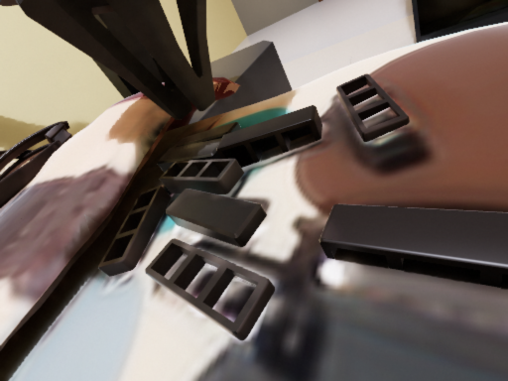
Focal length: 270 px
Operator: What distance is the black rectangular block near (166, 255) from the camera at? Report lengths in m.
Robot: 0.09
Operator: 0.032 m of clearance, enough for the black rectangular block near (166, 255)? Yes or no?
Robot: yes
